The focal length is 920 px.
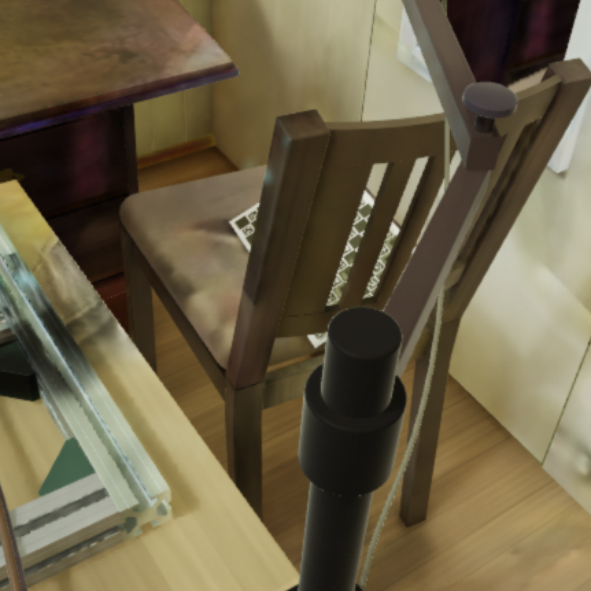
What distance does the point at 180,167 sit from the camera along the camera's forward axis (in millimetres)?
2223

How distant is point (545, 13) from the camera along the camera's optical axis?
4.052ft

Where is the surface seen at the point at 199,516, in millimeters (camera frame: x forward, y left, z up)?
(652, 67, -155)

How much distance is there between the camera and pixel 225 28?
2.05 m

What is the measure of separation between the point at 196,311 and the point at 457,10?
60.9cm

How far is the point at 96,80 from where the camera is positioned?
103.7 centimetres

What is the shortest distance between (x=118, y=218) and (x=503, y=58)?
2.262ft

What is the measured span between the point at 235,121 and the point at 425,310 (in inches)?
68.01

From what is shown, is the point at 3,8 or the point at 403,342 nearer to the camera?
the point at 403,342

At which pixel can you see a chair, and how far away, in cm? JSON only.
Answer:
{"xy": [235, 300], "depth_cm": 122.5}

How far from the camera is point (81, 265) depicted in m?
1.60

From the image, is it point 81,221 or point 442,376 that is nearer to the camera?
point 442,376

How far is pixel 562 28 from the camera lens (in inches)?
47.94

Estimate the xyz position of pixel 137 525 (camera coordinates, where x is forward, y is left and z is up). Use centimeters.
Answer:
(63.1, 10.7, -15.6)

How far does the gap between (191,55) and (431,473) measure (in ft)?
2.47

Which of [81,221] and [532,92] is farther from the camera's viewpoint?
[81,221]

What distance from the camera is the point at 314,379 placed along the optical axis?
430mm

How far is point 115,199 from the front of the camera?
5.104 ft
